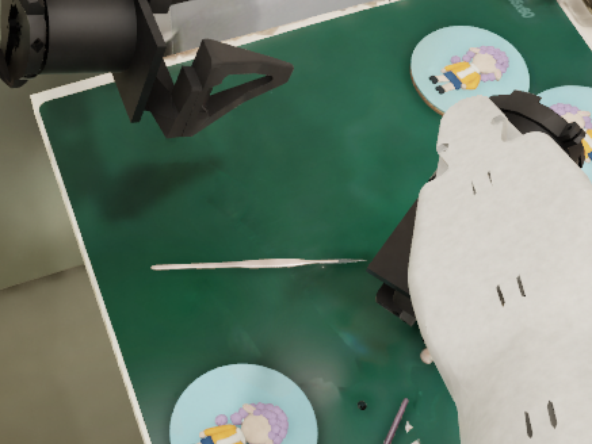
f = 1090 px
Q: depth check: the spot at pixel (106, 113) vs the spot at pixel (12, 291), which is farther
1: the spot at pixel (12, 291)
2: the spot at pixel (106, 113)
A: 1: the spot at pixel (12, 291)
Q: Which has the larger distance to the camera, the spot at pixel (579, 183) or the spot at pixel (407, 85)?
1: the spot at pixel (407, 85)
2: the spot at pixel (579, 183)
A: 1: the spot at pixel (407, 85)
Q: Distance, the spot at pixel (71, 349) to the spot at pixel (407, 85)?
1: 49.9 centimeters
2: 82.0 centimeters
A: 2: 82.0 centimeters
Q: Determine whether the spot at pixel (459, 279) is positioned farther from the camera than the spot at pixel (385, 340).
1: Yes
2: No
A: 2: No
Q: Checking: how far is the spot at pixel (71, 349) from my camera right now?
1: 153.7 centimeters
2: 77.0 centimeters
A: 1: 153.7 centimeters
